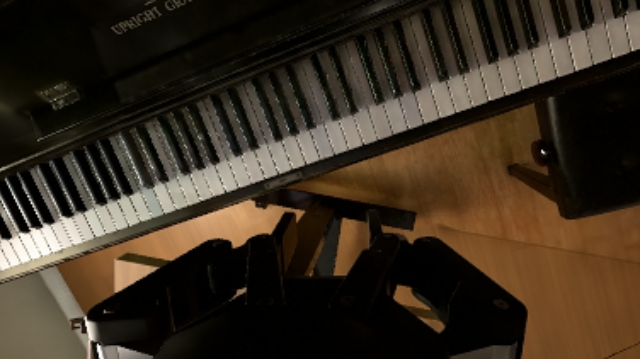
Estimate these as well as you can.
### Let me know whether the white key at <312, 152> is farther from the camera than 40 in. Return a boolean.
false

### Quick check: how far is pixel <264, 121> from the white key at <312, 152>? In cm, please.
8.7 cm

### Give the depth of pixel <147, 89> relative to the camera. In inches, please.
16.2 in

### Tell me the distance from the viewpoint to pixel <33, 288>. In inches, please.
60.6 in

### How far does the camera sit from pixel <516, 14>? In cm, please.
40.8 cm

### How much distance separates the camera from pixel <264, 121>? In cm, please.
51.0 cm

